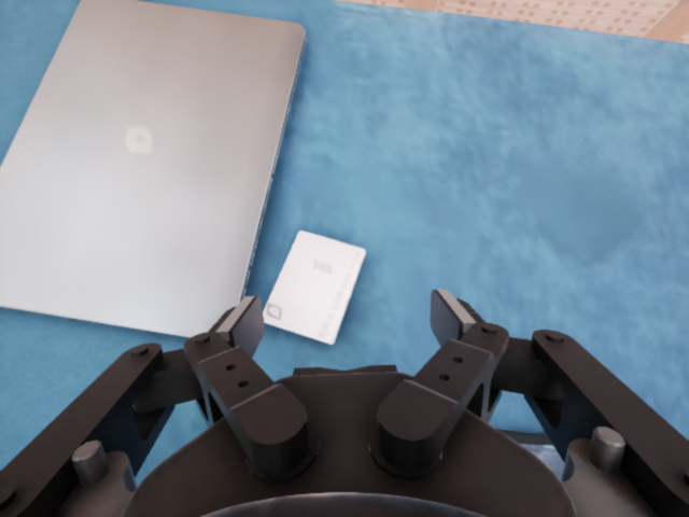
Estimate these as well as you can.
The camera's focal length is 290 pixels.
Which is at less depth: the white rectangular box at 301,307 or pixel 371,442?
pixel 371,442
Pixel 493,29 and pixel 31,416: which one is nearer to the camera?
pixel 31,416
In this image, is pixel 32,350 over 400 mm away from the camera?
no
